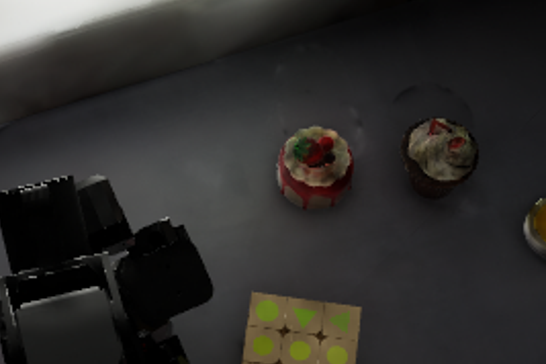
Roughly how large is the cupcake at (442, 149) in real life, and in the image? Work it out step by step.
Actual size ≈ 6.7 cm
Endpoints: (409, 176), (468, 129)
Size in the image = √((468 - 409)² + (176 - 129)²) = 75 px
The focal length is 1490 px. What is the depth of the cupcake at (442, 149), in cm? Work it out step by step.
Depth = focal length · actual size / size in the image = 1490 · 6.7 / 75 = 133.1 cm
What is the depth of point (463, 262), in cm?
128.9
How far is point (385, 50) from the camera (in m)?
1.389
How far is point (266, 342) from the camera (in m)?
1.178
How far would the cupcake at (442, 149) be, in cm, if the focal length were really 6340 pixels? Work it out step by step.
Depth = focal length · actual size / size in the image = 6340 · 6.7 / 75 = 566.4 cm
